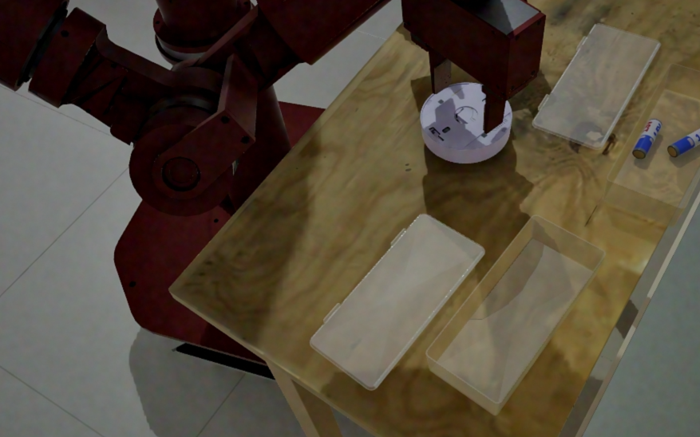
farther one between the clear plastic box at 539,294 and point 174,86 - The clear plastic box at 539,294
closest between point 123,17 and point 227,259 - Point 227,259
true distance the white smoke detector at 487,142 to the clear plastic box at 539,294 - 16.8 cm
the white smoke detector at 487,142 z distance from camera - 74.4 cm
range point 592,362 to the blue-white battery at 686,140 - 26.7 cm
